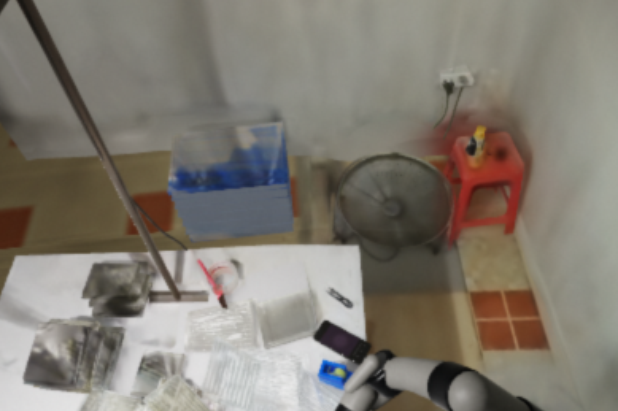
### So how far away from us is the grey floor fan at (405, 192) in this picture, in m?
about 2.31 metres

### Does the clear plastic case at (272, 316) fit in 0.4 metres of space side to side?
yes

### Looking at this photo, what's the depth of the clear plastic case at (272, 316), in m?
about 1.61 metres

